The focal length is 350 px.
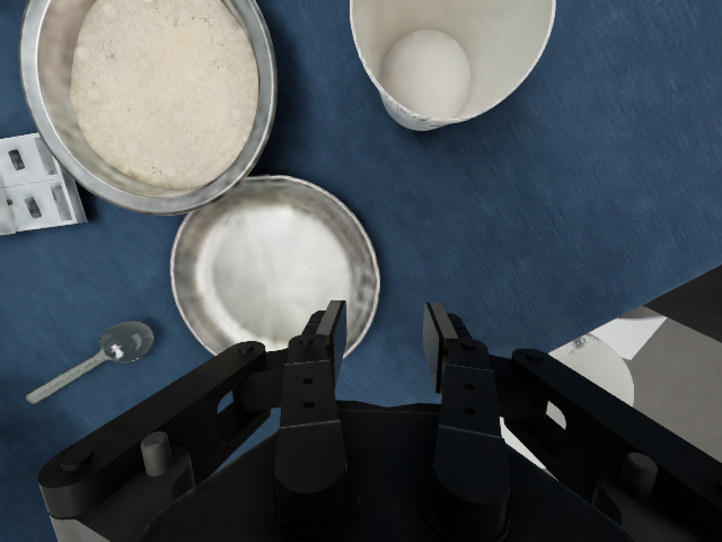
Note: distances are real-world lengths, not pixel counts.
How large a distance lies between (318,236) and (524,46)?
14.6cm

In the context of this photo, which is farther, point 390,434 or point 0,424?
point 0,424

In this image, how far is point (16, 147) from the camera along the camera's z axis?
0.733ft

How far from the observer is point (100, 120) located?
199mm

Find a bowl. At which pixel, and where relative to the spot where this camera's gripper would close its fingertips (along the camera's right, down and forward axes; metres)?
(117, 43), offset (-0.142, -0.148, 0.035)

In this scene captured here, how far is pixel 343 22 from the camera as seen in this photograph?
201mm

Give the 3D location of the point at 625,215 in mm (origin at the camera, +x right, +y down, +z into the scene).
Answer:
(164, -35, 217)

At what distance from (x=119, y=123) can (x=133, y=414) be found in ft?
0.613

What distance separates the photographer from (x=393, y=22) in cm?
17.5

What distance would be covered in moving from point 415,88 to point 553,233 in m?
0.124

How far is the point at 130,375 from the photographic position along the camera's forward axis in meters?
0.267

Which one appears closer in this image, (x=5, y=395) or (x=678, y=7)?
(x=678, y=7)

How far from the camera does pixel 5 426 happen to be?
11.29 inches

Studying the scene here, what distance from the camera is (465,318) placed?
240mm

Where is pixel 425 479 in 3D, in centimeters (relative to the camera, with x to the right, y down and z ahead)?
(1.2, 3.8, 6.4)

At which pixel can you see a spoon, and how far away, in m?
[122,343], 0.259 m

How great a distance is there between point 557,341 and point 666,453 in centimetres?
18.5

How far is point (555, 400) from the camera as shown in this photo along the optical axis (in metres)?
0.090

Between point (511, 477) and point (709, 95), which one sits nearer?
point (511, 477)
